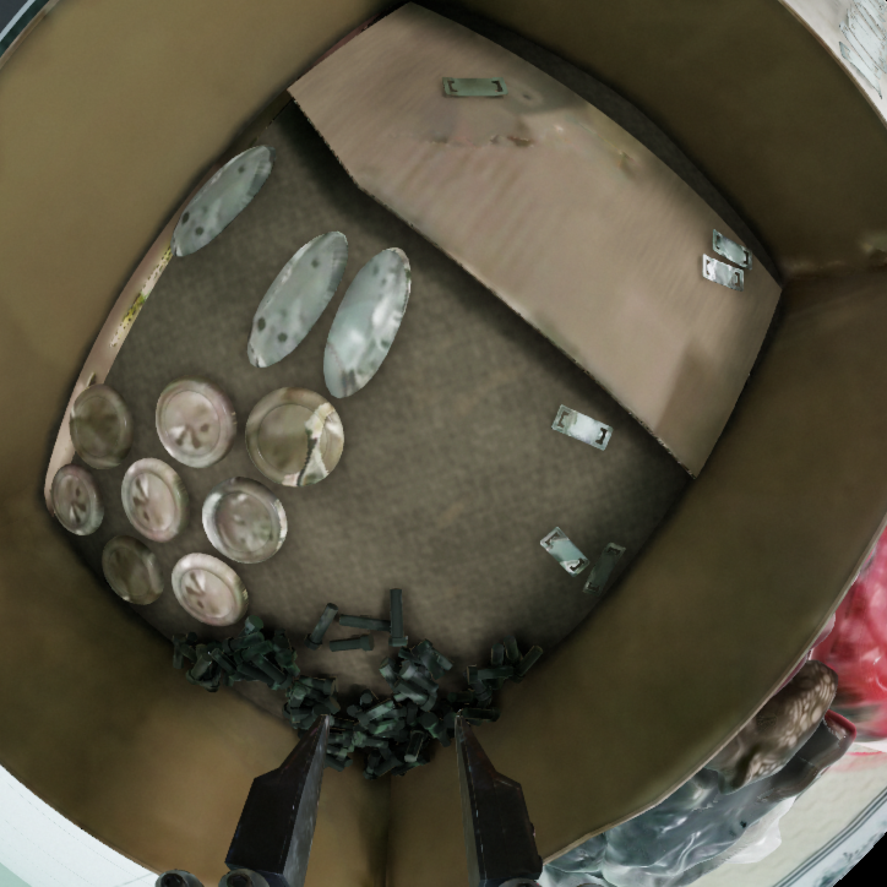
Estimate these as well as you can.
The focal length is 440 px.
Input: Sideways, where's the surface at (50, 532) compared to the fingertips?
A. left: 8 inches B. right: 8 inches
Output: A
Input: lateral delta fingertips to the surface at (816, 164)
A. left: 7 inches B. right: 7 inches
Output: B
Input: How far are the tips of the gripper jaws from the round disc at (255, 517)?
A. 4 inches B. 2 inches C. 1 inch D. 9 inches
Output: A
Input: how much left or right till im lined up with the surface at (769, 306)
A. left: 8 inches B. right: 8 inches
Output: B
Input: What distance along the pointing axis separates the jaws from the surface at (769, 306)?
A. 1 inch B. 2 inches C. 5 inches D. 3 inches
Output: D
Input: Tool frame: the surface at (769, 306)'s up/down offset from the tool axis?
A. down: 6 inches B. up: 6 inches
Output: B
